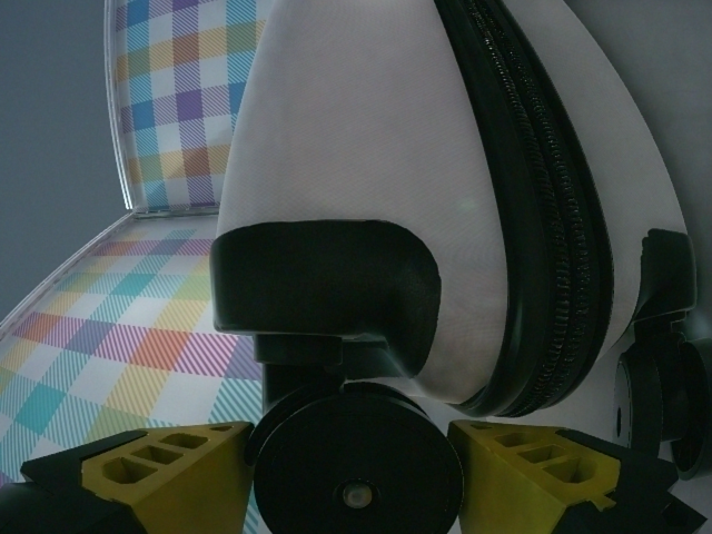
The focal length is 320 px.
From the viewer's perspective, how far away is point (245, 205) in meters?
0.084

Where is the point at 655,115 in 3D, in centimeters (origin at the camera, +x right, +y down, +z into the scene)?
(15.6, -7.9, 10.0)

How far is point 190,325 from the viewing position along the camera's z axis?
0.491m

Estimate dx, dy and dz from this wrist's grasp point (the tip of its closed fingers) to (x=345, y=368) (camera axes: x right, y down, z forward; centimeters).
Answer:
(-0.3, -1.0, 4.2)

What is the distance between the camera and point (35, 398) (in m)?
0.293

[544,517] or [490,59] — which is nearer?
[544,517]

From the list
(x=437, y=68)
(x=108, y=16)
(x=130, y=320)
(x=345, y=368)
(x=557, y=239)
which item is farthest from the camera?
(x=108, y=16)

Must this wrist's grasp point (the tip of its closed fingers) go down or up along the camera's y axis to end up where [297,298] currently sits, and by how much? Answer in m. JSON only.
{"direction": "up", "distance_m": 0.046}

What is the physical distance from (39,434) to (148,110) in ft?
2.932

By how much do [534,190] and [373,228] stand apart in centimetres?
4.5

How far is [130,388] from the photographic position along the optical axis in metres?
0.360

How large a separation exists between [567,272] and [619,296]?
0.029m

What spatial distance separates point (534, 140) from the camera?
77mm

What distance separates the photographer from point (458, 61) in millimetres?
91

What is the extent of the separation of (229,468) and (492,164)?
0.107 m

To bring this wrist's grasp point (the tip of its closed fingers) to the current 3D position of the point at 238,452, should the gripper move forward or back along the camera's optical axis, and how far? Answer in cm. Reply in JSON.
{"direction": "back", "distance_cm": 1.7}

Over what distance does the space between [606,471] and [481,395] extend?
0.051 metres

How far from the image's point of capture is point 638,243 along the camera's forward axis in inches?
3.01

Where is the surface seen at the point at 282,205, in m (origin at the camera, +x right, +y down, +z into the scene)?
(-0.019, -0.016, 0.081)

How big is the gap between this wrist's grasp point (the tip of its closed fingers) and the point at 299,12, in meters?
0.166

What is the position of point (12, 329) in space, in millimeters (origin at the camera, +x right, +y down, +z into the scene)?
(-747, 137, 395)

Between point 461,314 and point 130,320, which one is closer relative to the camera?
point 461,314

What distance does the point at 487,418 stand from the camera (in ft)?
1.059

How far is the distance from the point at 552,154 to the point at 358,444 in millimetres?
95

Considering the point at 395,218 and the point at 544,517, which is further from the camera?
the point at 395,218

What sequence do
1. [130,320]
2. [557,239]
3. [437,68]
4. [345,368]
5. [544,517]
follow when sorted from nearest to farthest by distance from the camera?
1. [544,517]
2. [557,239]
3. [437,68]
4. [345,368]
5. [130,320]

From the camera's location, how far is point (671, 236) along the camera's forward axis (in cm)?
7.9
